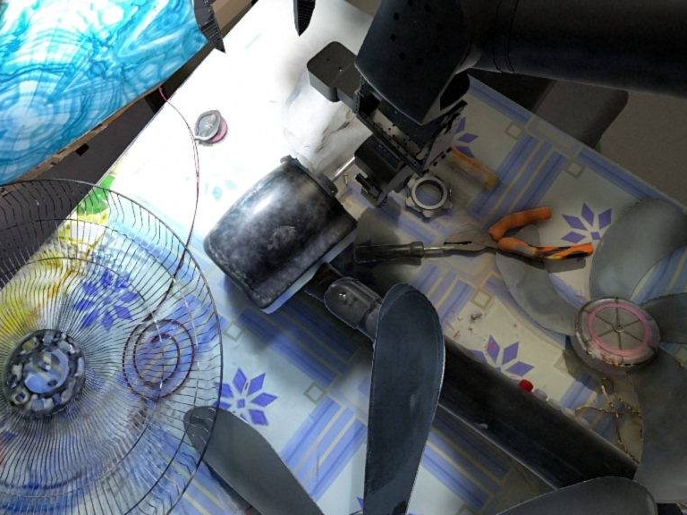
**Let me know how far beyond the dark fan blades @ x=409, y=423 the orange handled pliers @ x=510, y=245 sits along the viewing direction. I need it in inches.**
5.4

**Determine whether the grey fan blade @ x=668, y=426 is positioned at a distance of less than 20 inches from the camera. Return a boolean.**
false

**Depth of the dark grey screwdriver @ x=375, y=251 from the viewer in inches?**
27.9

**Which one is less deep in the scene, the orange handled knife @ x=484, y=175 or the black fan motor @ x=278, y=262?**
black fan motor

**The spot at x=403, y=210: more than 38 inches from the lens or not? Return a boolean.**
false

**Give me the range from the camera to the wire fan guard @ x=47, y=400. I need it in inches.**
25.8

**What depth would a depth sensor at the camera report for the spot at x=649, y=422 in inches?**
24.2

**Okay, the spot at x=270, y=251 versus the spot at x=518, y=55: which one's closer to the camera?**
spot at x=518, y=55

